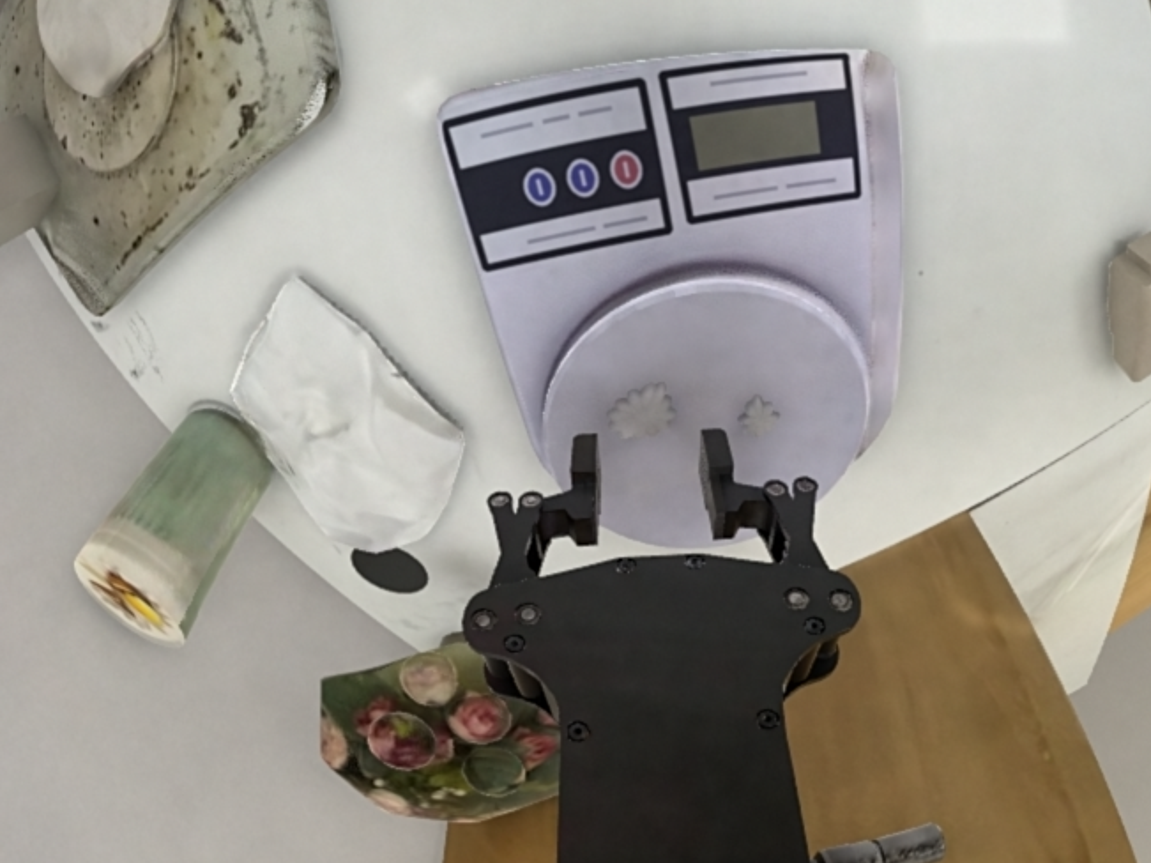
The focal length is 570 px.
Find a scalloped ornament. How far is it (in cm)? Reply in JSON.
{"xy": [653, 402], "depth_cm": 21.5}
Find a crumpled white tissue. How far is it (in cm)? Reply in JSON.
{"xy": [322, 409], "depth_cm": 24.4}
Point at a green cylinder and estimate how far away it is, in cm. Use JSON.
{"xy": [131, 573], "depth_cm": 16.4}
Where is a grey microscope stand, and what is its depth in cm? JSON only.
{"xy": [121, 229], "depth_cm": 18.6}
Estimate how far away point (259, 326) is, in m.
0.23
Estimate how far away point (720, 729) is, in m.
0.09
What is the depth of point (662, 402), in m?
0.22
